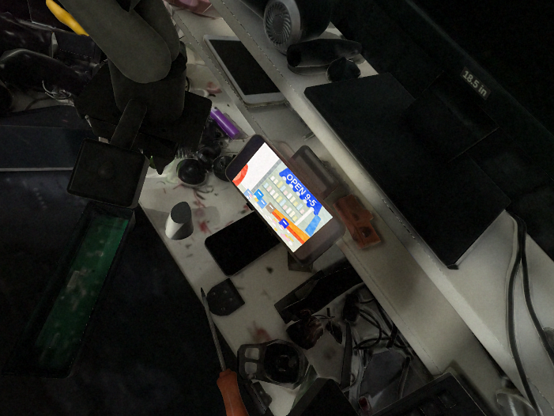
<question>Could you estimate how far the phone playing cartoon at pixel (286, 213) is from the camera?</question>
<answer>about 32.7 cm</answer>
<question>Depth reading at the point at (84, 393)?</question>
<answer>about 26.5 cm</answer>
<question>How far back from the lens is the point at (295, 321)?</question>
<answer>about 37.5 cm</answer>
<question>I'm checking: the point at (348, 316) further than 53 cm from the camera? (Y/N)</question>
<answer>N</answer>
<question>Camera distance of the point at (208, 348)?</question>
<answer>about 32.2 cm</answer>
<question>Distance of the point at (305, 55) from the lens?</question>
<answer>about 28.0 cm</answer>
